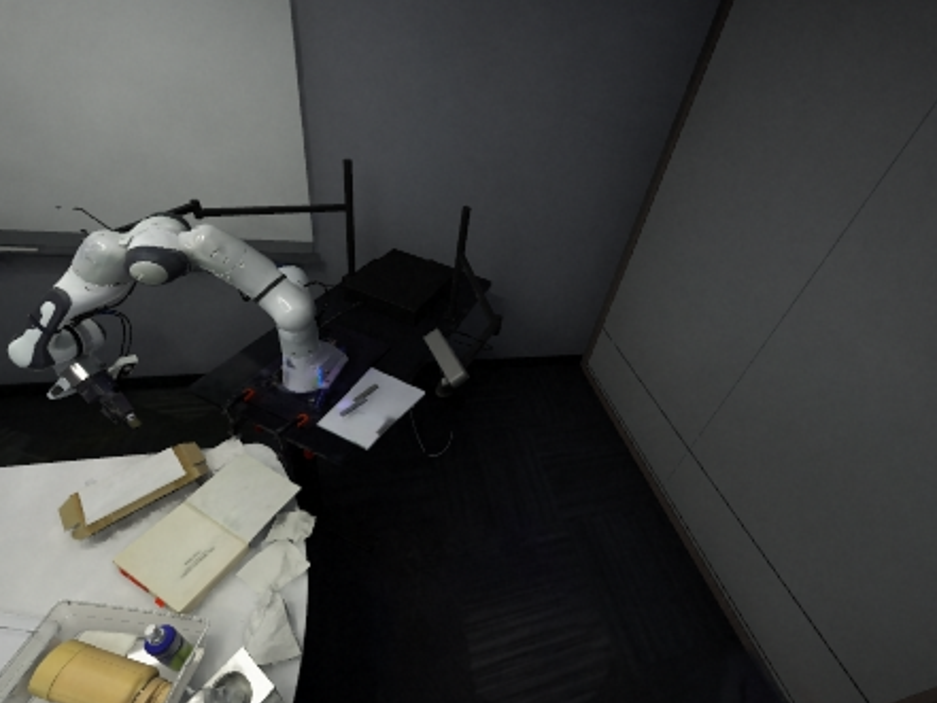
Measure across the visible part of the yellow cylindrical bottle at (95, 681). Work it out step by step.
Actual size ≈ 21.2 cm
Opposite edges: (40, 663), (137, 696)
Size in the image = √((137 - 40)² + (696 - 663)²) = 102 px
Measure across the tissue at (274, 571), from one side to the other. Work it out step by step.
Actual size ≈ 11.3 cm
Opposite edges: (261, 552), (284, 585)
Size in the image = √((284 - 261)² + (585 - 552)²) = 40 px
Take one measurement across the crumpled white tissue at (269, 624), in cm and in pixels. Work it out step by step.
Actual size ≈ 10.8 cm
Opposite edges: (244, 634), (288, 618)
Size in the image = √((288 - 244)² + (634 - 618)²) = 47 px
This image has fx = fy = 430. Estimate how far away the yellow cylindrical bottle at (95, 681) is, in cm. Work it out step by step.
Distance from the camera = focal length × actual size / size in the image = 430 × 21.2 / 102 = 89.4 cm
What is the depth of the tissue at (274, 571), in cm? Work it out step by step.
Distance from the camera = focal length × actual size / size in the image = 430 × 11.3 / 40 = 121.5 cm
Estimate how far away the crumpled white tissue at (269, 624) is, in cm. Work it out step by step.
Distance from the camera = focal length × actual size / size in the image = 430 × 10.8 / 47 = 98.8 cm
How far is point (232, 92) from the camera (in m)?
1.602
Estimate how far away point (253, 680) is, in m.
0.876
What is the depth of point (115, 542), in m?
1.130
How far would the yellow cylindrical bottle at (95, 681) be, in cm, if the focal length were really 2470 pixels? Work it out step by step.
Distance from the camera = focal length × actual size / size in the image = 2470 × 21.2 / 102 = 513.4 cm
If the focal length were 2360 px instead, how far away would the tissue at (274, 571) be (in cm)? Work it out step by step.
Distance from the camera = focal length × actual size / size in the image = 2360 × 11.3 / 40 = 666.7 cm
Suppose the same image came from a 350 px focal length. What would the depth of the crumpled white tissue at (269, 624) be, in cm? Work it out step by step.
Distance from the camera = focal length × actual size / size in the image = 350 × 10.8 / 47 = 80.4 cm
